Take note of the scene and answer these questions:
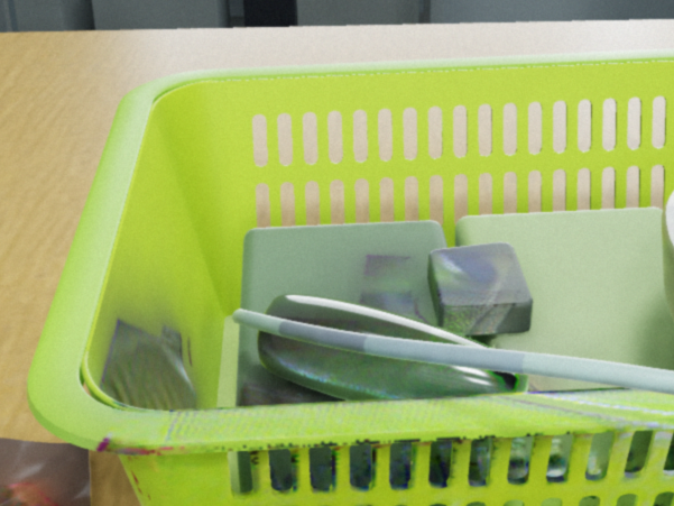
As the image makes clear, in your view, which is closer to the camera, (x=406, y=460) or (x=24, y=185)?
(x=406, y=460)

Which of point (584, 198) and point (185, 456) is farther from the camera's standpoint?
point (584, 198)

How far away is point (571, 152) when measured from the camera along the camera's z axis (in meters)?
0.40

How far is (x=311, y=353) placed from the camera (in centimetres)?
28.9

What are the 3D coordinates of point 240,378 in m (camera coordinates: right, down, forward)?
(-0.024, 0.032, 0.311)

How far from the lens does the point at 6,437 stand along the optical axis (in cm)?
35.6

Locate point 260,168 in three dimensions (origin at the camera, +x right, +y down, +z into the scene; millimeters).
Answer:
(-25, -27, 398)

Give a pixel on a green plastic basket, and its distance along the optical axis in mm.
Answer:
[174,144], 385 mm

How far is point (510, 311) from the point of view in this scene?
32.0 cm

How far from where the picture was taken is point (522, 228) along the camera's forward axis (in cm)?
37.7

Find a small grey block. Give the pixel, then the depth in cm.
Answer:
(483, 299), 32.2 cm

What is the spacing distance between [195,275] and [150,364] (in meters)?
0.08

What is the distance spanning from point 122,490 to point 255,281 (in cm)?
6.9

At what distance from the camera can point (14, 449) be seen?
34.0 cm

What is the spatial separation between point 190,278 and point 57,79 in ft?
0.94

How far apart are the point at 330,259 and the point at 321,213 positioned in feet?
0.14

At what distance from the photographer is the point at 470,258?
1.121 feet

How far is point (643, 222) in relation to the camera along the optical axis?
37.7cm

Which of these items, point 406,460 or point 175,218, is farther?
point 175,218
